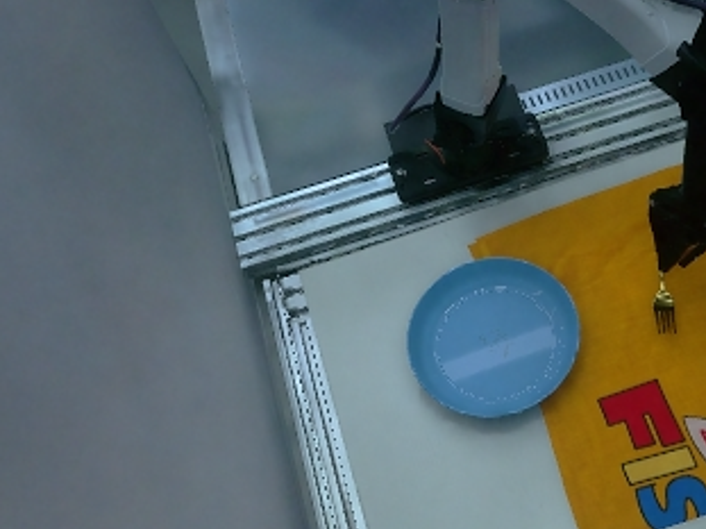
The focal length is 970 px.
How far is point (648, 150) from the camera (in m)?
1.252
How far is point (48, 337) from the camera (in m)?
0.576
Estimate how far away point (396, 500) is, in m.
1.067
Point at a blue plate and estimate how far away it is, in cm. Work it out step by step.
Location: (525, 334)
Edge pixels: (433, 397), (553, 277)
Size in pixels = √((553 - 433)² + (397 - 277)²) = 170 px
Actual size ≈ 19.7 cm
Depth = focal length × actual size / size in pixels = 970 × 19.7 / 170 = 112.4 cm
